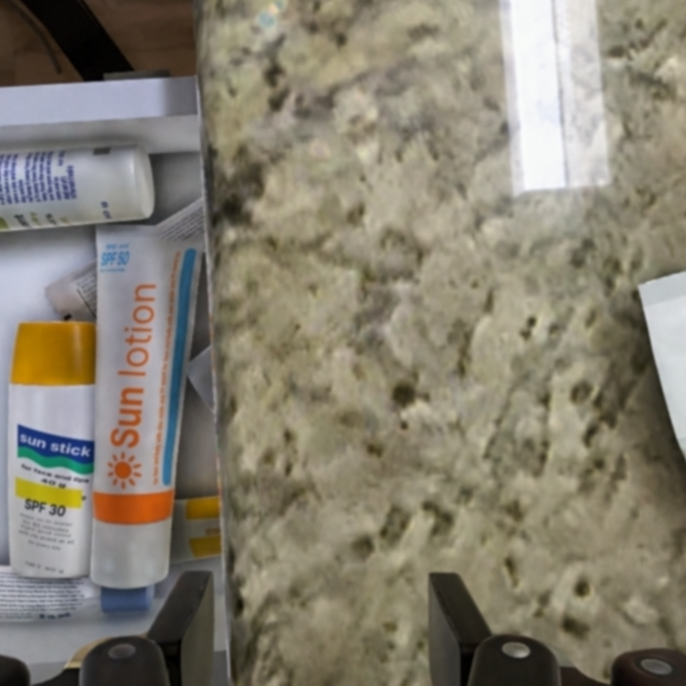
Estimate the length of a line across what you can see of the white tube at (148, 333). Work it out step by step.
Actual size ≈ 13.2 cm
Edge pixels: (146, 523), (150, 225)
Size in the image = √((150 − 146)² + (523 − 225)²) = 298 px
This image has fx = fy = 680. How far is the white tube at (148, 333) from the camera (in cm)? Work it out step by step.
Distance = focal length × actual size ÷ size in the image = 680 × 13.2 ÷ 298 = 30.1 cm
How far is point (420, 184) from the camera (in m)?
0.21
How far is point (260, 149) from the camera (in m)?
0.21
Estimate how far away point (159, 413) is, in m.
0.30
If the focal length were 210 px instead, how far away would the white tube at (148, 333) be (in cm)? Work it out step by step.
Distance = focal length × actual size ÷ size in the image = 210 × 13.2 ÷ 298 = 9.3 cm
